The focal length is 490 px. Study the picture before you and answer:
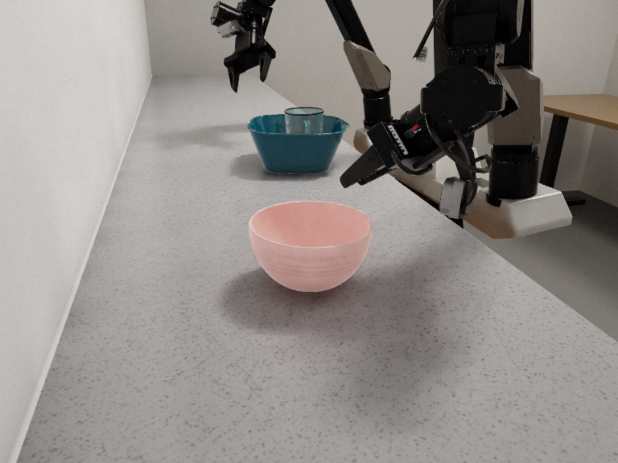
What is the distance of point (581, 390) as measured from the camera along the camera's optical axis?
17.23 inches

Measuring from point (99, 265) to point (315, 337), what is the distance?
31.8cm

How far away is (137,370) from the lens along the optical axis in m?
0.45

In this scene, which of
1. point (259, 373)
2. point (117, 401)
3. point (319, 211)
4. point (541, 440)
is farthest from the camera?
point (319, 211)

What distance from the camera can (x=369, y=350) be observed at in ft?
1.59

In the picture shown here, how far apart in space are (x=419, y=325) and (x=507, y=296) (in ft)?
0.44

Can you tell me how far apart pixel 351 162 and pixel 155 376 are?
2.520ft

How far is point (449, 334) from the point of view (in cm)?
51.2

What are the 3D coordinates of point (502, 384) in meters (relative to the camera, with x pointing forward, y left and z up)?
(0.443, -0.175, -0.138)

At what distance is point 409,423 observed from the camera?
39.9 centimetres

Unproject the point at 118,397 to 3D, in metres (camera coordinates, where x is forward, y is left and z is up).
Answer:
(0.421, 0.163, -0.142)

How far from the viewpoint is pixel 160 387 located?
43.3 cm

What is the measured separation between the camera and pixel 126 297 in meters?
0.57

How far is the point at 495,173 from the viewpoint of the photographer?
0.84m

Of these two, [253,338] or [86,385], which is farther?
[253,338]

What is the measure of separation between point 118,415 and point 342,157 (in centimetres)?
86.1

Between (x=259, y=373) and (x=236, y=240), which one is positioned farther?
(x=236, y=240)
